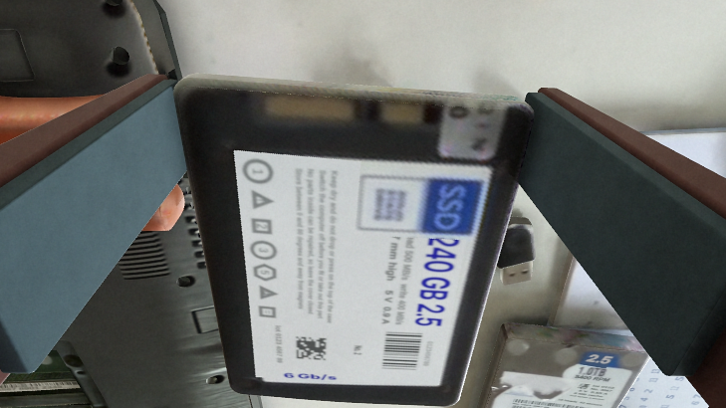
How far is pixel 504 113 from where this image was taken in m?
0.089

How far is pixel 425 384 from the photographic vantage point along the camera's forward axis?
0.132 metres

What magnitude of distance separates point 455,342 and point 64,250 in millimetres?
101

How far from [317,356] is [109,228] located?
0.078 meters

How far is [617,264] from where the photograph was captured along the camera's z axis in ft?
0.202

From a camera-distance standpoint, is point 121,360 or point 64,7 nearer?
point 64,7

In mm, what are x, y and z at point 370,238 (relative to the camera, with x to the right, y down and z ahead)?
(2, 8, 104)

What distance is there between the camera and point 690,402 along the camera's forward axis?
0.827ft

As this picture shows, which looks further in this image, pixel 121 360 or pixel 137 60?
pixel 121 360

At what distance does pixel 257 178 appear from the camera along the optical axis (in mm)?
96

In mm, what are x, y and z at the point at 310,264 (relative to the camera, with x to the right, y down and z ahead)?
(-14, 15, 108)

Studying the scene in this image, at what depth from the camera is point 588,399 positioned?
23.1 centimetres

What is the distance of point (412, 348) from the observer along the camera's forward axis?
124 mm

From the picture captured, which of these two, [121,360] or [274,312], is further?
[121,360]

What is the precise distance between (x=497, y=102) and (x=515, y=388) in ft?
0.647

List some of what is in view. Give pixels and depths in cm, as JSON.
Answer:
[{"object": "solid state drive", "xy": [360, 310], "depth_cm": 11.6}]

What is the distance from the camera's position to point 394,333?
0.396ft

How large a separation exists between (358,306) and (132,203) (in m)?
0.065
